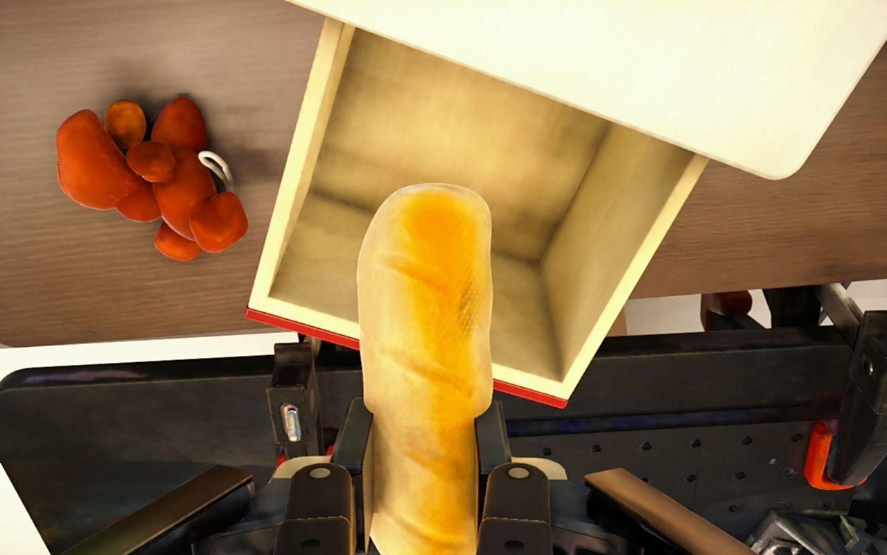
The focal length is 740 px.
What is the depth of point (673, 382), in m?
0.368
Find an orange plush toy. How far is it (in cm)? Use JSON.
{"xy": [152, 173], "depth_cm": 27.5}
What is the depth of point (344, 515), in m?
0.131
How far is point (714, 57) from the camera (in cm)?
18.2
